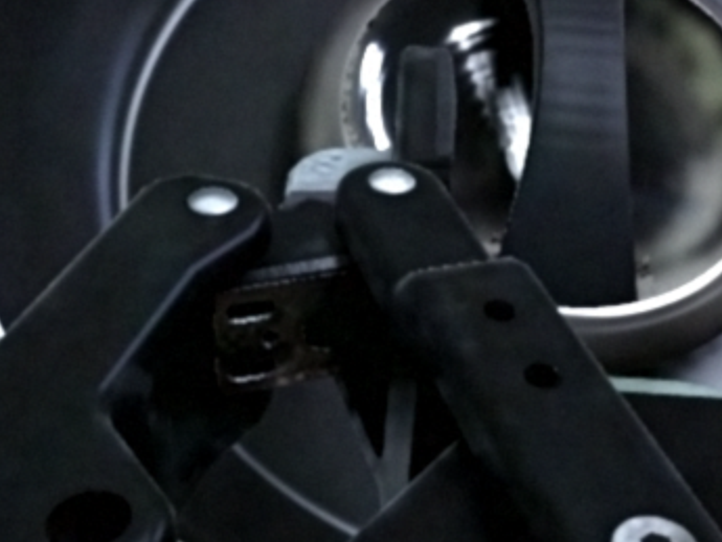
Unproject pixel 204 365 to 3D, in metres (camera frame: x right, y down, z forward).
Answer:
(-0.016, 0.010, 0.122)

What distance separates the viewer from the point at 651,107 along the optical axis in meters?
0.219

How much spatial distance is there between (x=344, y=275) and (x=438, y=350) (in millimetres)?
27

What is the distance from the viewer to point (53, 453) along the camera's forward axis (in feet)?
0.280

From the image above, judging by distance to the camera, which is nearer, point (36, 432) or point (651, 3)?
point (36, 432)

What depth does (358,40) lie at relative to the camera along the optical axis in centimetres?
20.9

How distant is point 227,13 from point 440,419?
0.150 m

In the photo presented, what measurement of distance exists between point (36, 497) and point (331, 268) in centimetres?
4.5

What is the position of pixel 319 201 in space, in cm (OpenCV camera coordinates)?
(-0.5, -0.8, 12.8)

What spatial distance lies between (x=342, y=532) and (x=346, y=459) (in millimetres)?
13

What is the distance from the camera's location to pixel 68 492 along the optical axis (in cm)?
8.2

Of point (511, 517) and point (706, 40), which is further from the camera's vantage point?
point (706, 40)

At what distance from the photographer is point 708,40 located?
0.216 metres

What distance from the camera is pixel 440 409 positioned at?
104 millimetres

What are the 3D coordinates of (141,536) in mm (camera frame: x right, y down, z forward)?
(-15, 18, 79)

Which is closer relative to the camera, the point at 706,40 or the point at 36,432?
the point at 36,432

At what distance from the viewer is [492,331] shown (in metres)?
0.093

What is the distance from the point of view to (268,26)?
0.765ft

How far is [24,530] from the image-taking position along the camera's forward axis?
7.9 cm

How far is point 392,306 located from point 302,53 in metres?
0.134

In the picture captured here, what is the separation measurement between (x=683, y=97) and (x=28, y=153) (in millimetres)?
120
